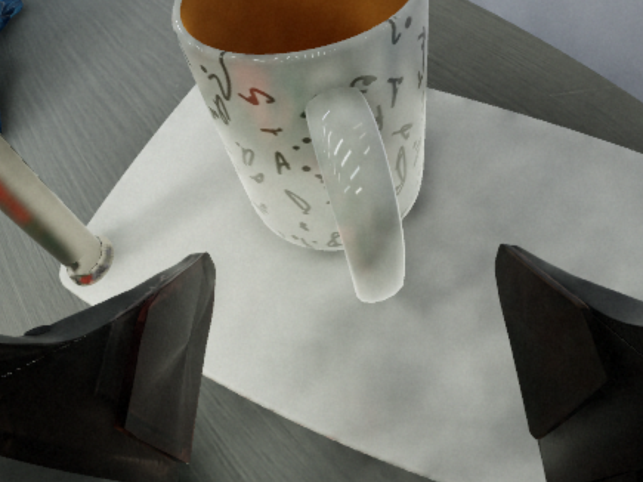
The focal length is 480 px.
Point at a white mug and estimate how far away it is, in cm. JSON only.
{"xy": [315, 43], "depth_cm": 22.4}
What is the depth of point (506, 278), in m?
0.14
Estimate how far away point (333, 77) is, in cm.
13.5
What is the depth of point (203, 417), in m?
0.25
